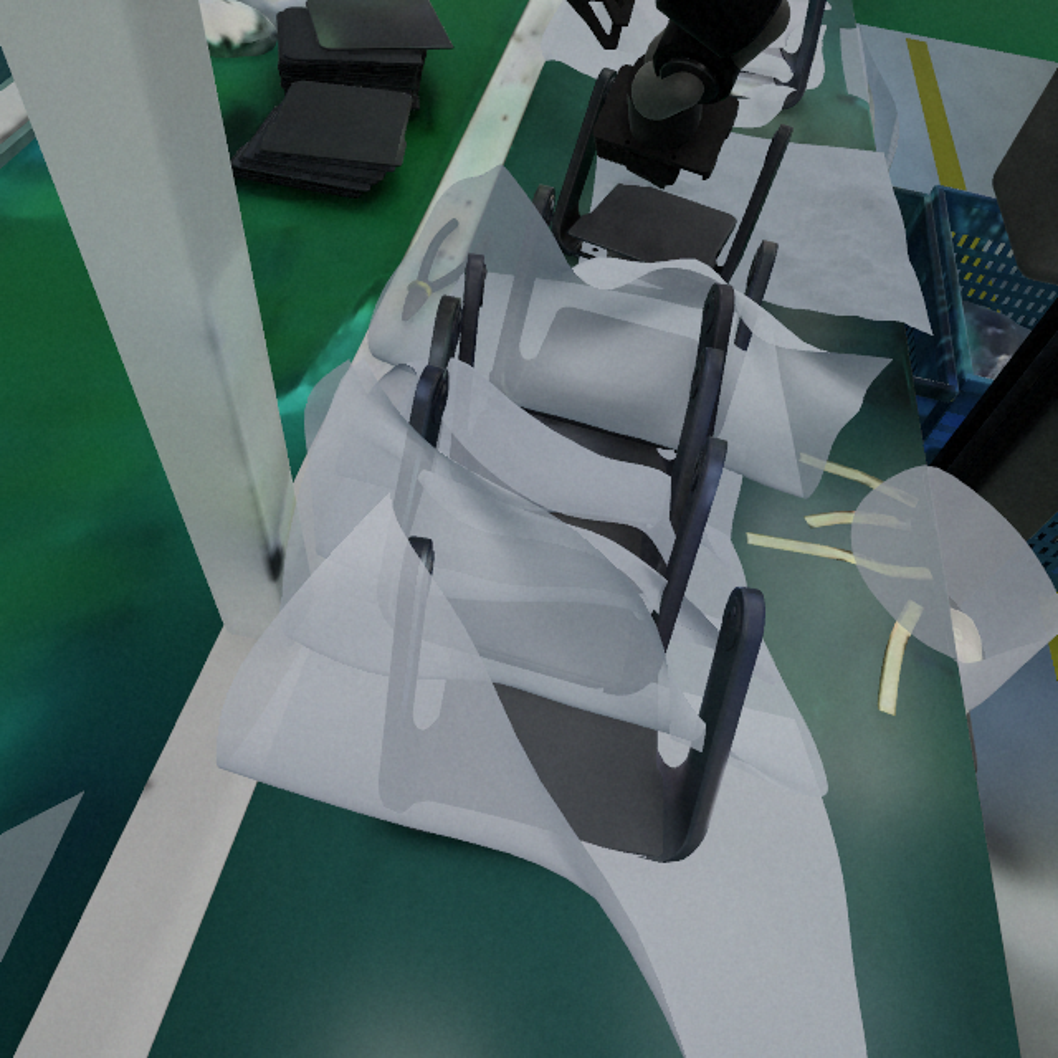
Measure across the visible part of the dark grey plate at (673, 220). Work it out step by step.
True size ≈ 12.8 cm
Edge pixels: (595, 207), (720, 249)
Apparent size = √((720 - 595)² + (249 - 207)²) = 132 px
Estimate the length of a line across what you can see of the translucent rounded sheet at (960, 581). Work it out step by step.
True size ≈ 15.8 cm
Edge pixels: (880, 484), (1026, 661)
Apparent size = √((1026 - 880)² + (661 - 484)²) = 229 px
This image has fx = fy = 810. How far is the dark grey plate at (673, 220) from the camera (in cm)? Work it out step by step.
Depth = focal length × true size / apparent size = 810 × 12.8 / 132 = 78.5 cm
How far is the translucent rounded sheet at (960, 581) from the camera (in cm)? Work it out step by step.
Depth = focal length × true size / apparent size = 810 × 15.8 / 229 = 55.9 cm
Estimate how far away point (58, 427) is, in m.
0.59
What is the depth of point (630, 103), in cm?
61.1
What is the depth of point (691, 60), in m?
0.53
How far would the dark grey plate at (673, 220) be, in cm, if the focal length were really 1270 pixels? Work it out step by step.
Depth = focal length × true size / apparent size = 1270 × 12.8 / 132 = 123.2 cm
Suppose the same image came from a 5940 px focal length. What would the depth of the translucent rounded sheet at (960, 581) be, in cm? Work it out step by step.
Depth = focal length × true size / apparent size = 5940 × 15.8 / 229 = 409.8 cm
